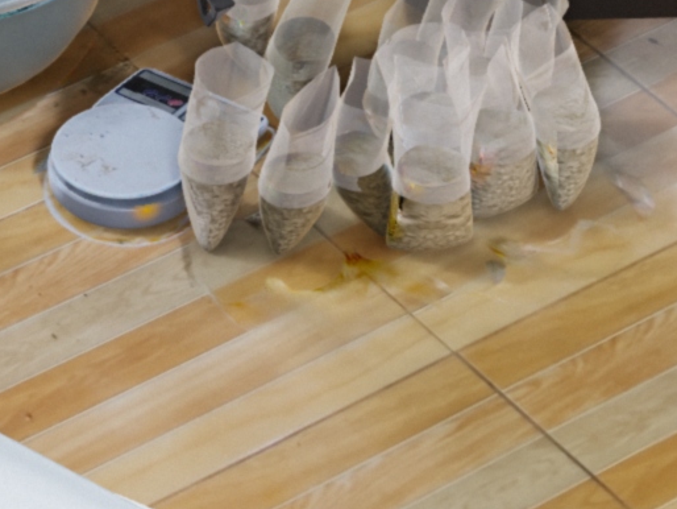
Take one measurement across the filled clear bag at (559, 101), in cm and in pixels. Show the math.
Real span ~ 17.8 cm
Opposite edges: (536, 9), (581, 189)
Span in pixels = sqrt((581 - 536)**2 + (189 - 9)**2) = 186 px
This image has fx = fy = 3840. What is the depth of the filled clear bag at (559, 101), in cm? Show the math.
Depth = focal length * real span / span in pixels = 3840 * 17.8 / 186 = 367.5 cm
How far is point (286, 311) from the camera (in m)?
3.521
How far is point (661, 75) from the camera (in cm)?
382.6
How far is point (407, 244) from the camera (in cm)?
358.2
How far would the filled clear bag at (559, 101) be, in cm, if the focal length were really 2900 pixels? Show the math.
Depth = focal length * real span / span in pixels = 2900 * 17.8 / 186 = 277.5 cm
